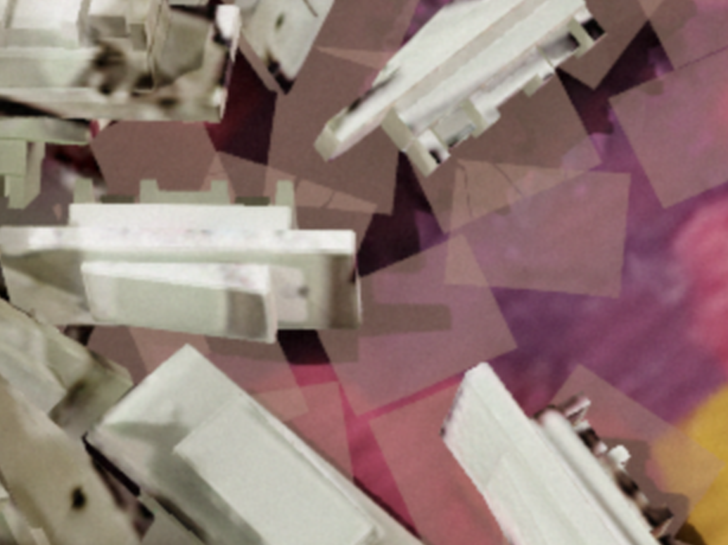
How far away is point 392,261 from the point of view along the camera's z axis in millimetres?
525

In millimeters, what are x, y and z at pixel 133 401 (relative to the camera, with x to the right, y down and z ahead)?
(-35, 20, 500)

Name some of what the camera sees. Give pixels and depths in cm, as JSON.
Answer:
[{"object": "off-white plastic fitting", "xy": [29, 39], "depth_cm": 48.5}]

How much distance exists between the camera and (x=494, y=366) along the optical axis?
20.43 inches

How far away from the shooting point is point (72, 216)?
0.510 meters

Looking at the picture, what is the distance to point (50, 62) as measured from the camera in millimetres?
485

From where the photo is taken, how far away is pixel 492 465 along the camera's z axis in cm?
50.2

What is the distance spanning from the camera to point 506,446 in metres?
0.494

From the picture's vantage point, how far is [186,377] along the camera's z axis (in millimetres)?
504

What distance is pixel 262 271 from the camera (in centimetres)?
50.4
